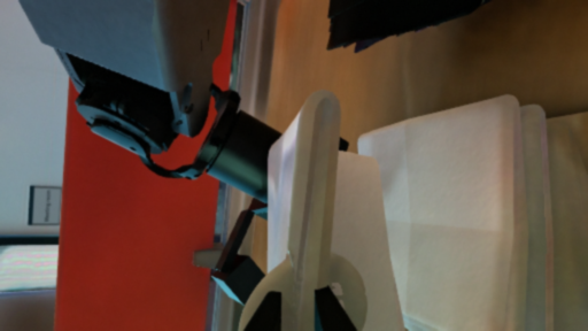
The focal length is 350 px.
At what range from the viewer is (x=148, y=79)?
0.646 feet

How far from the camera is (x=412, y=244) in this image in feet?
0.840

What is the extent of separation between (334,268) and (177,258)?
2.466 feet

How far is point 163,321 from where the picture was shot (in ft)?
2.573

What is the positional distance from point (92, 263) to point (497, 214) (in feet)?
2.491

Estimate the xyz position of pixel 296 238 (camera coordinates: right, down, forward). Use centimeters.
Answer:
(0.1, 2.1, 10.2)

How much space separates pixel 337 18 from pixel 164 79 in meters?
0.177

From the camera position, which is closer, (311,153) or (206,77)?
(311,153)

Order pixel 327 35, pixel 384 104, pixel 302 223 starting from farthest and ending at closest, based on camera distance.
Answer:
pixel 327 35 > pixel 384 104 > pixel 302 223

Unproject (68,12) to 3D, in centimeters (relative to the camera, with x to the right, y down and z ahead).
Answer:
(-11.3, -7.7, 17.6)

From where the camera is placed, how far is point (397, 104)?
363mm

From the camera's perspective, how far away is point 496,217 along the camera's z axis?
0.655 ft

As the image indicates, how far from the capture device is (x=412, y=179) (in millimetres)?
259

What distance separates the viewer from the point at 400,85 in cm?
36.2

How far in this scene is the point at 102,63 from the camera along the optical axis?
7.85 inches

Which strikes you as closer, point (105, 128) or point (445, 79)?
point (105, 128)

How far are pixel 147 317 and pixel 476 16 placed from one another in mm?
816
